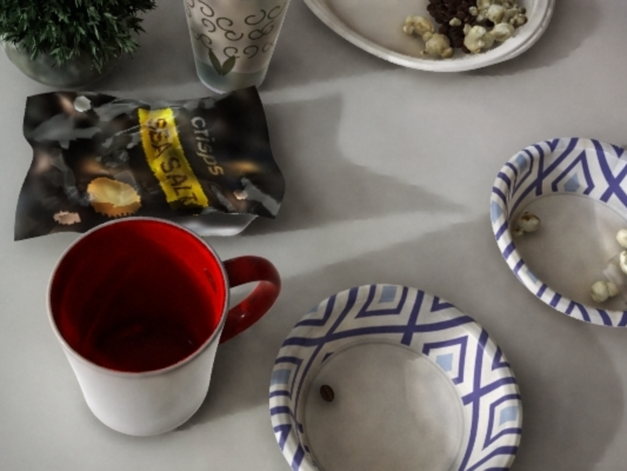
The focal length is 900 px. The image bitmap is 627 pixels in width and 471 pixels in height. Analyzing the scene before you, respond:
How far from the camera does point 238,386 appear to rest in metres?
0.55

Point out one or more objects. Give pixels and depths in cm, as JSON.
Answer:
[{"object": "black snack bag", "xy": [206, 168], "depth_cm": 57.8}, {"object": "patterned bowl", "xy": [598, 181], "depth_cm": 65.5}, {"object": "green potted plant", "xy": [47, 32], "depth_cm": 56.6}, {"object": "popcorn", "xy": [533, 225], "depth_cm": 62.9}]

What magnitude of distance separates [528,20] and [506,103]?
0.260ft

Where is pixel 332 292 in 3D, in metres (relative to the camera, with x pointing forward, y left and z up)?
(0.594, -0.012, -0.038)

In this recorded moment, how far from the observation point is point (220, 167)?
1.913 ft

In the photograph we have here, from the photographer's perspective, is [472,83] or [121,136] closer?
[121,136]

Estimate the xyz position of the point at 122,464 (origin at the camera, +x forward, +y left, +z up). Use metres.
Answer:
(0.517, 0.109, -0.131)

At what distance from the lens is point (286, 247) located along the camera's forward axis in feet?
1.99

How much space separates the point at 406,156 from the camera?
663 millimetres

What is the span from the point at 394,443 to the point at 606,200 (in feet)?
0.83

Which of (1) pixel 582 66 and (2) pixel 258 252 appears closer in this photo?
(2) pixel 258 252

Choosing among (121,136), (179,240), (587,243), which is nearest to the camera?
(179,240)

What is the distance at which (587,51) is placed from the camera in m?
0.75

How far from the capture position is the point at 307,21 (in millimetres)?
721

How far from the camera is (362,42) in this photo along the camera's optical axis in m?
0.69

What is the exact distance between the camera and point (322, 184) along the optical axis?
63.9cm

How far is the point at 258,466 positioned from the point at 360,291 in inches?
4.79

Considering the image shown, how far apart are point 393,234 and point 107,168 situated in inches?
7.79
